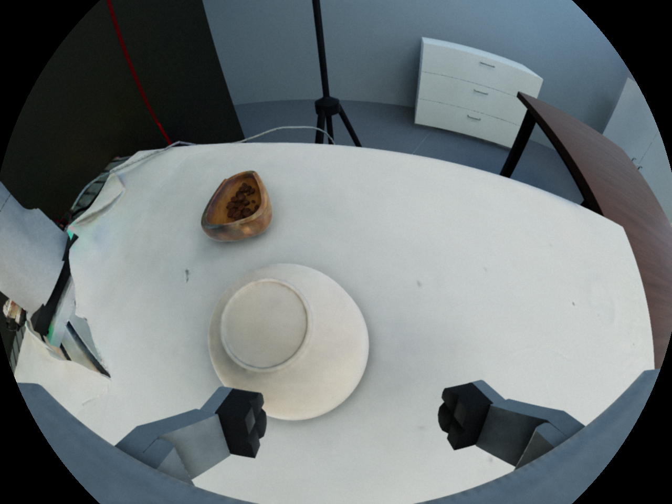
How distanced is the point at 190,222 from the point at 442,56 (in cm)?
175.9

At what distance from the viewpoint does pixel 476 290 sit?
0.179 metres

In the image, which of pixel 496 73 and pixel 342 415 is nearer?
pixel 342 415

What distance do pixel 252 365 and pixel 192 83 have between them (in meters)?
1.014

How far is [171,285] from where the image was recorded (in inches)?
7.98

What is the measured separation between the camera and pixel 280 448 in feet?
0.413

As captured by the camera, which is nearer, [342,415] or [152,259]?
[342,415]

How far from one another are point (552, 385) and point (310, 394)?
0.207m

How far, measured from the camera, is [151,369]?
156 millimetres

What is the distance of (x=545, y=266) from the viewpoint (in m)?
0.182

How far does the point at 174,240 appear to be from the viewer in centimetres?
23.5

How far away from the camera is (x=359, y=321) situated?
148mm

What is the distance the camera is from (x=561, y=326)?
0.147 metres

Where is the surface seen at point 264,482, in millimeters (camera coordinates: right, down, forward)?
(-52, 168, 110)

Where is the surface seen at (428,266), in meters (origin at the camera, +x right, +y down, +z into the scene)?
(0.080, 0.013, 0.196)

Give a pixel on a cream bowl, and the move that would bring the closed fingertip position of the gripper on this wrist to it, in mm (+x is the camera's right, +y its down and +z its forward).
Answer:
(284, 327), offset (-33, -14, 50)

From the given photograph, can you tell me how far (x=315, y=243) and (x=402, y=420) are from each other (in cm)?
16.5
